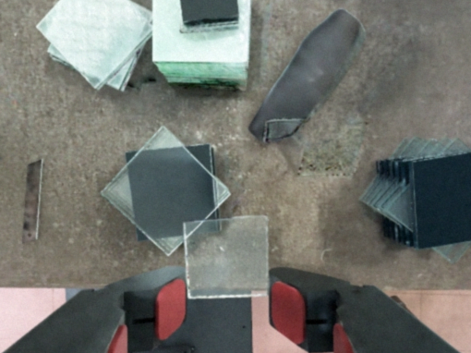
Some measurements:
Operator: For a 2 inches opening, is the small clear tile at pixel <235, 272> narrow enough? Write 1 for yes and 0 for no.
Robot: 0
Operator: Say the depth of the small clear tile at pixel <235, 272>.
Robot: Roughly 6.6 inches from the viewpoint.
